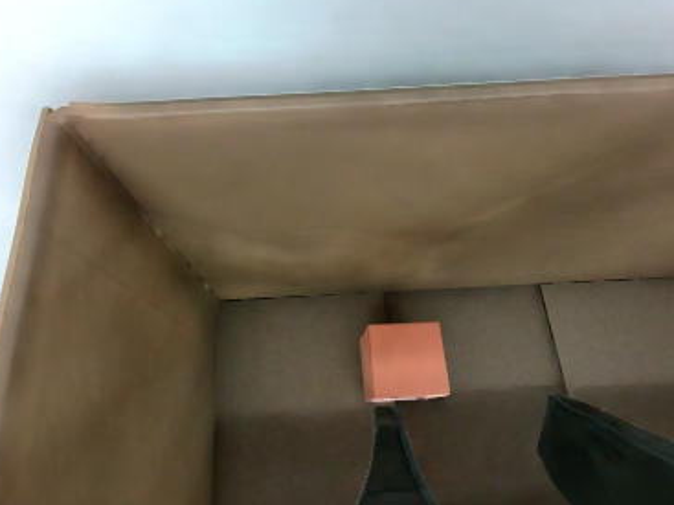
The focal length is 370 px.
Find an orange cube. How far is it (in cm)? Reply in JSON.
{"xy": [414, 346], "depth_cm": 17.7}
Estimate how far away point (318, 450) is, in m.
0.196
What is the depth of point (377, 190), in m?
0.127
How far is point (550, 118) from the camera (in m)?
0.103
